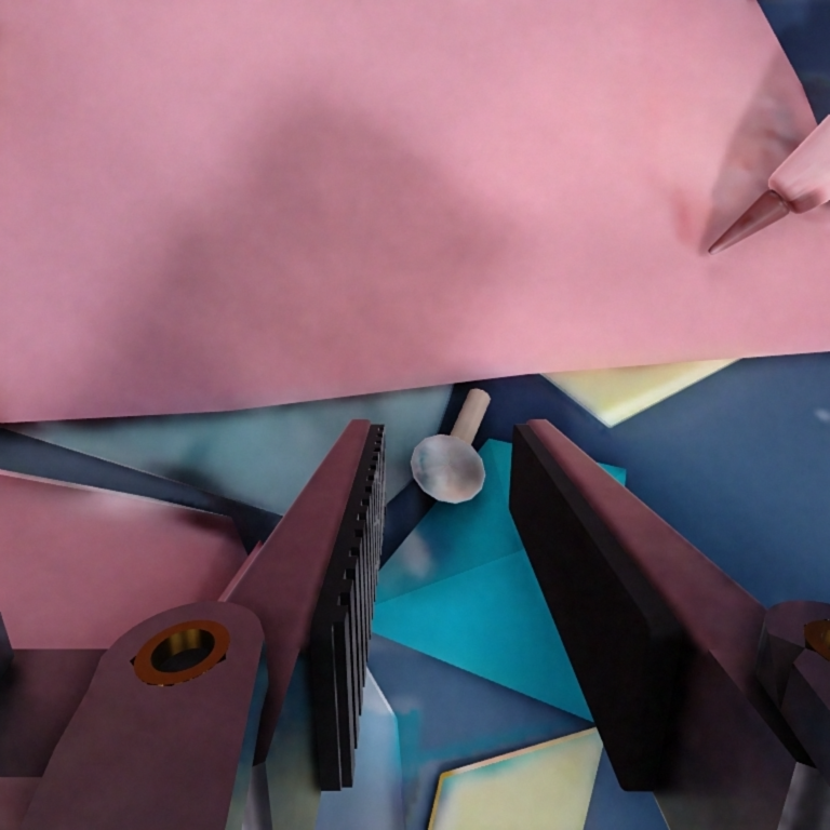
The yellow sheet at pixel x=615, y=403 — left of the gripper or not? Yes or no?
No
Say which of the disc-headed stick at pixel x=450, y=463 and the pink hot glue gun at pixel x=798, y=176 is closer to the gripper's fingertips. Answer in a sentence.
The disc-headed stick — that one's closer.
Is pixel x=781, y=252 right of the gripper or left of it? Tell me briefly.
right
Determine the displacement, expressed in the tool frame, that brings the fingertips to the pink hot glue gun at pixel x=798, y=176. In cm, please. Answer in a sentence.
Move the gripper 8.4 centimeters right, 6.3 centimeters up and 2.9 centimeters forward.
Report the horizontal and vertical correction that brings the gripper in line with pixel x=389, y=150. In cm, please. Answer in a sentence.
It needs 1.5 centimeters left and 7.6 centimeters up.
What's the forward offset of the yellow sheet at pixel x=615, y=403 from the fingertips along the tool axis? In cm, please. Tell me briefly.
2.7 centimeters from the fingertips.
